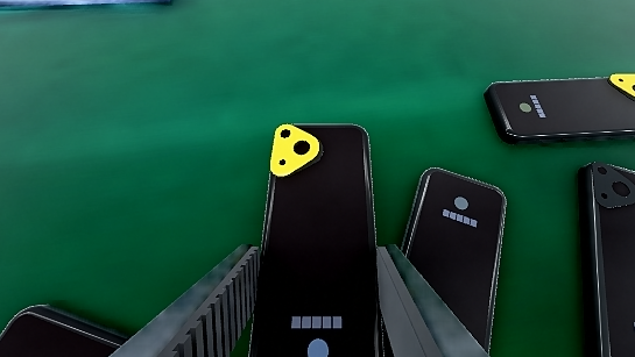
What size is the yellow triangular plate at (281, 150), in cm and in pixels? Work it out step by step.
True size ~ 2.1 cm
Edge pixels: (272, 148), (316, 155)
Size in the image = sqrt((316 - 272)**2 + (155 - 148)**2) = 45 px
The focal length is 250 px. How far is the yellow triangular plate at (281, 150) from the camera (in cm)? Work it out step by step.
Distance = focal length * true size / size in the image = 250 * 2.1 / 45 = 11.7 cm
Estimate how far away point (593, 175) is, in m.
0.142
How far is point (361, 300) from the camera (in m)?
0.091
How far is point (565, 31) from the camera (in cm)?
20.3
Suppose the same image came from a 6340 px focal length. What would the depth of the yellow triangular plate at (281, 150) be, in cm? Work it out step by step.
Distance = focal length * true size / size in the image = 6340 * 2.1 / 45 = 295.9 cm
